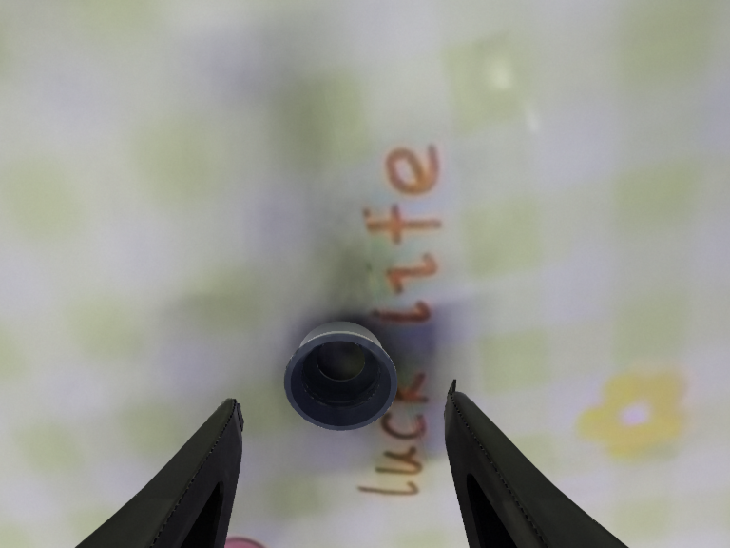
The spot at pixel (492, 262) and the grey coupler ring located at (378, 379): distance (meters)? Tell me briefly.
About 0.054 m, straight-line.

Along the viewing direction, how far away is the grey coupler ring located at (378, 379) (meters)? Tell me briefly.
The depth is 0.118 m.

How far from the camera would you say the spot at pixel (254, 368) is (meters)? Tell me briefly.
0.124 m from the camera.

So how far is the spot at pixel (254, 368) from the spot at pixel (419, 293) (meters)? Tell me briefly.
I get 0.066 m.

Does the camera see the spot at pixel (439, 466) from a shorter distance than the spot at pixel (67, 55)?
No

From this vantage point, how far off is the spot at pixel (654, 156) (meters)? Tell me briefly.
Its depth is about 0.110 m.

Please verify whether the lens is less than 0.2 m from the spot at pixel (419, 293).
Yes

If I'm looking through this camera, how far away is the spot at pixel (492, 262) (meters)? Tell me briefly.
0.117 m, roughly.

